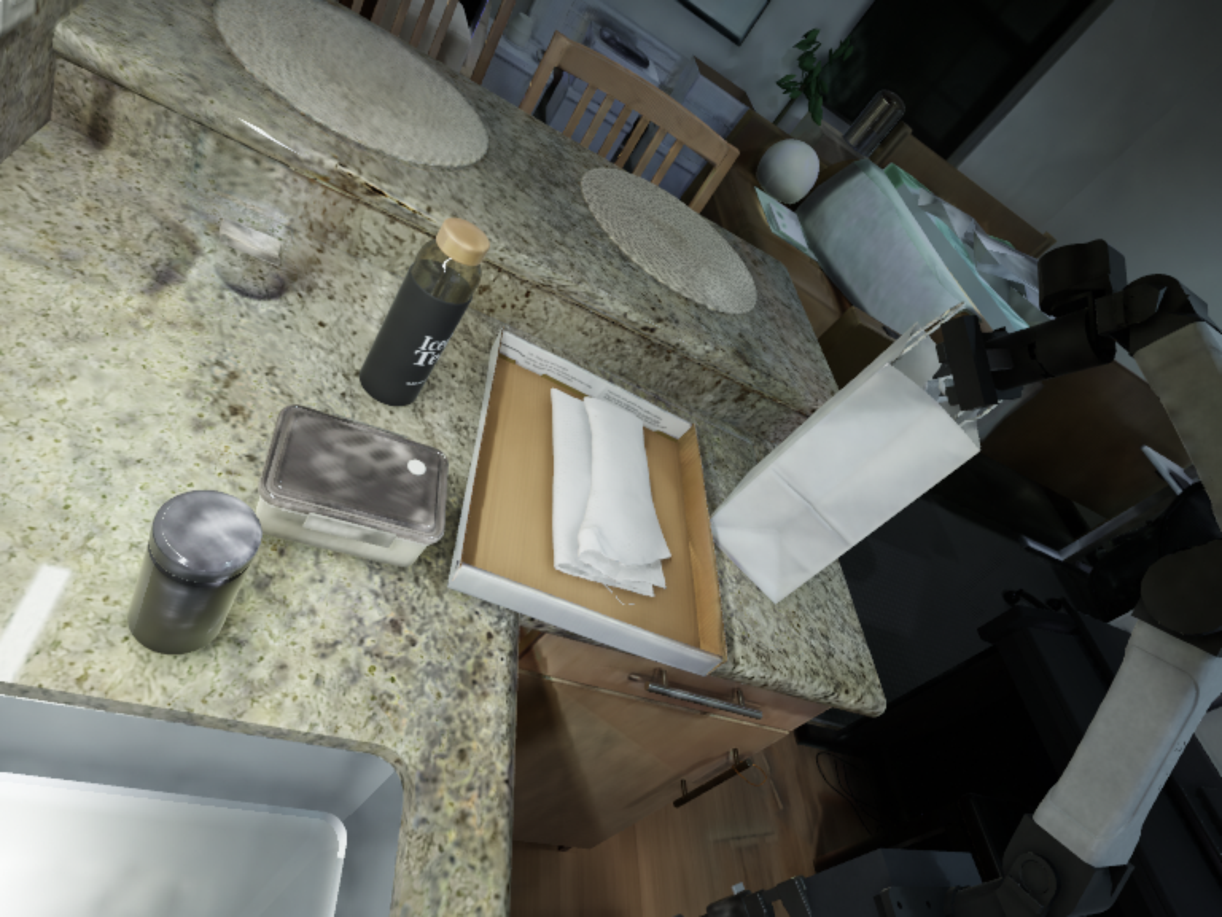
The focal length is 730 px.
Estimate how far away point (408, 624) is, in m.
0.680
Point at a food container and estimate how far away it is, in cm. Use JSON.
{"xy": [317, 476], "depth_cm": 64.4}
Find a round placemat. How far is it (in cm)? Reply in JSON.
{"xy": [354, 88], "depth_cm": 101.9}
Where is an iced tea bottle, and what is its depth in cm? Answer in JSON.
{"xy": [435, 282], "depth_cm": 73.3}
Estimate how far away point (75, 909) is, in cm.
54.8
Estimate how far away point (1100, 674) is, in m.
1.640
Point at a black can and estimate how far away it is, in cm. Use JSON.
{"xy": [199, 593], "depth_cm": 49.8}
